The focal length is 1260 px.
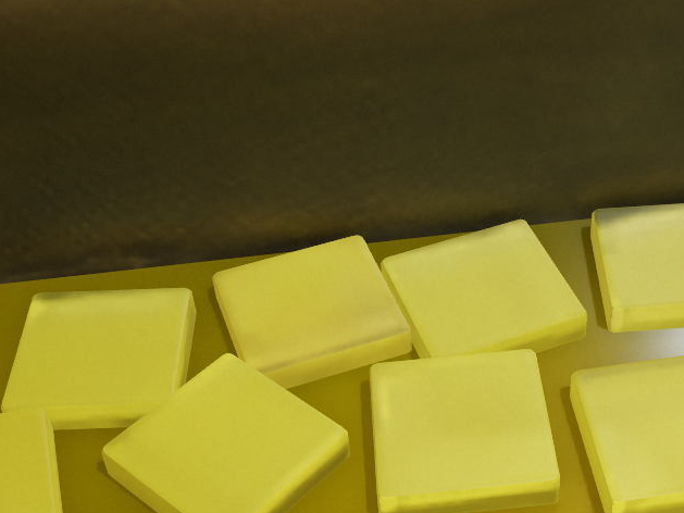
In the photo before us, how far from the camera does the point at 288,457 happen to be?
358mm

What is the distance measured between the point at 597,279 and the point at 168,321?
0.466 feet

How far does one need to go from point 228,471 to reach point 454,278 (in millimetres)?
101

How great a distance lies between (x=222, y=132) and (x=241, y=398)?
3.43 inches

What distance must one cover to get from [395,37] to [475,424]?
0.12 m

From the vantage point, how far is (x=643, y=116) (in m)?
0.41

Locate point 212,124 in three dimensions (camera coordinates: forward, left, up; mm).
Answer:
(404, 40, 42)

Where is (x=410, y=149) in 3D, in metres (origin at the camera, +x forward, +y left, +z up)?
(0.416, -0.023, 0.035)

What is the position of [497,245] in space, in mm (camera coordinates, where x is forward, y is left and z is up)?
(419, -52, 4)

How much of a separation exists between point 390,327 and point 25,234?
0.13 metres

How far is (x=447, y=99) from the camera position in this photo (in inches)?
15.91

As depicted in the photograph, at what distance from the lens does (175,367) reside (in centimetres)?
38.9

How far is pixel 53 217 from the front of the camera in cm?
42.3

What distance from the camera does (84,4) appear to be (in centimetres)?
37.3

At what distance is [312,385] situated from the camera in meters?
0.39

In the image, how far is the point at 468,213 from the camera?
436 millimetres

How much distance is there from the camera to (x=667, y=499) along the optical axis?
338mm

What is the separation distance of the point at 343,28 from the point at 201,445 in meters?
0.13
